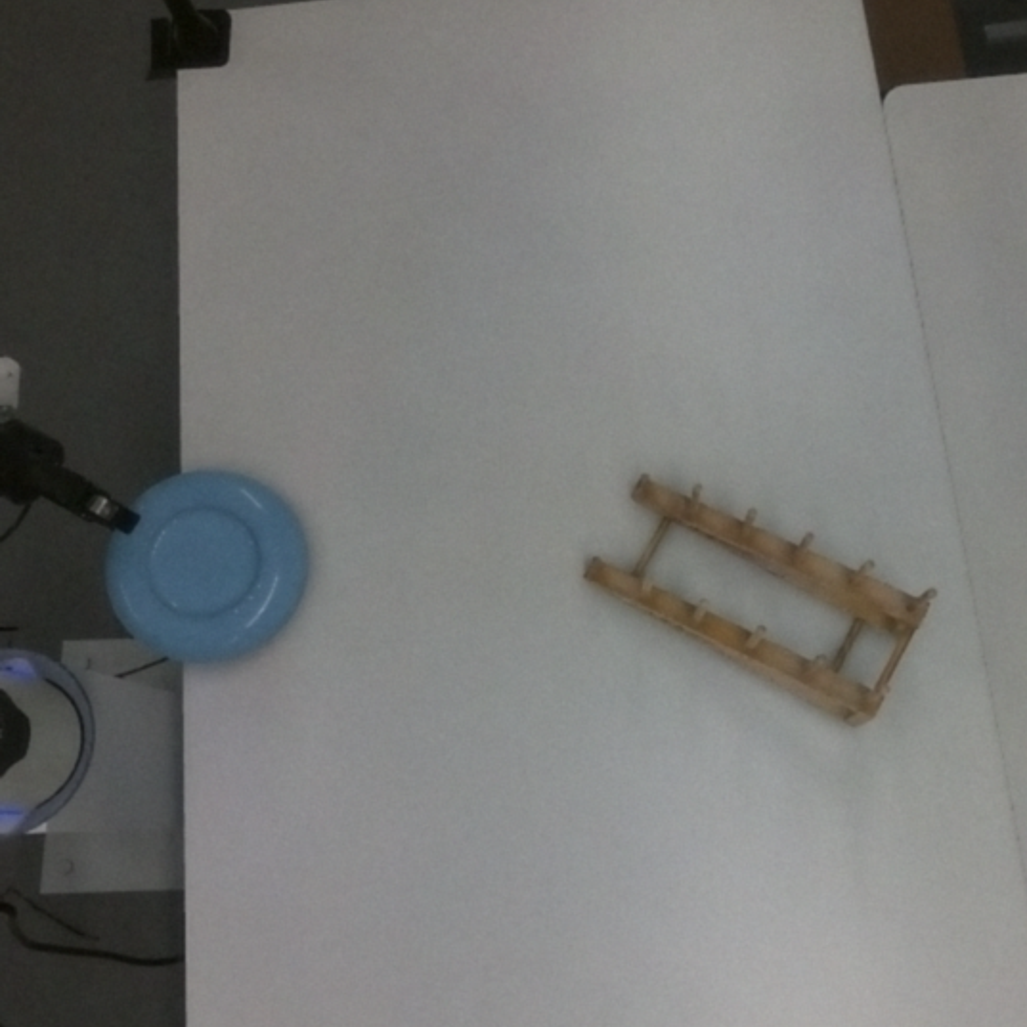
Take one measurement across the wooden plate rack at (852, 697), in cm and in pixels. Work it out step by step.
Real span ≈ 13.0 cm
Edges: (724, 655), (786, 541)
Span in the image = sqrt((786 - 724)^2 + (655 - 541)^2) = 130 px
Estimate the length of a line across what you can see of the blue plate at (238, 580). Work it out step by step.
Real span ≈ 19.4 cm
Edges: (105, 566), (307, 566)
Span in the image = 307 - 105 = 202 px
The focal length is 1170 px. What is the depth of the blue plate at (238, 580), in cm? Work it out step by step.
Distance from the camera = focal length * real span / span in the image = 1170 * 19.4 / 202 = 112.4 cm
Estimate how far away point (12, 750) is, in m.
1.161
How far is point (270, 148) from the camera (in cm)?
132.3
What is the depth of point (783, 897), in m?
1.108
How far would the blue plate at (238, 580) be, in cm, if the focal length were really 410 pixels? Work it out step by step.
Distance from the camera = focal length * real span / span in the image = 410 * 19.4 / 202 = 39.4 cm
